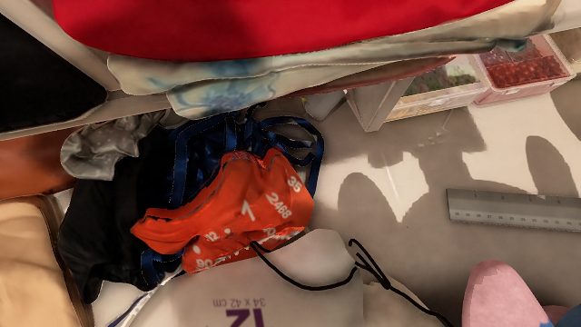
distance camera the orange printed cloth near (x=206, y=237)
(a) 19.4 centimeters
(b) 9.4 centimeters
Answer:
a
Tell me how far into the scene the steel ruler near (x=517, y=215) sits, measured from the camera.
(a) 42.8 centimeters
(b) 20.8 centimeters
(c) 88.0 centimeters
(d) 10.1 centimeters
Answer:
b
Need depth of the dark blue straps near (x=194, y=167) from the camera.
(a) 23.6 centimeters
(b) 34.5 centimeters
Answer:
a
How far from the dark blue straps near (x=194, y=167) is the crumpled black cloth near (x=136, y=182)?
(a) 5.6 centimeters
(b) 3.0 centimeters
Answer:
a
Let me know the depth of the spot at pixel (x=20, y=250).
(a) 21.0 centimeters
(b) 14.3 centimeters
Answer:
a
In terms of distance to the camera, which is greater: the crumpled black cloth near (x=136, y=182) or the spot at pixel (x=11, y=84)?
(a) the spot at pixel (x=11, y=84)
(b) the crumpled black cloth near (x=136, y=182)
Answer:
b
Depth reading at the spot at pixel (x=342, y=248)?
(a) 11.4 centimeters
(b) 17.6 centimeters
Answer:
b
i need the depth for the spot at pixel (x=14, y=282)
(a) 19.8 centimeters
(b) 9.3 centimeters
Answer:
a
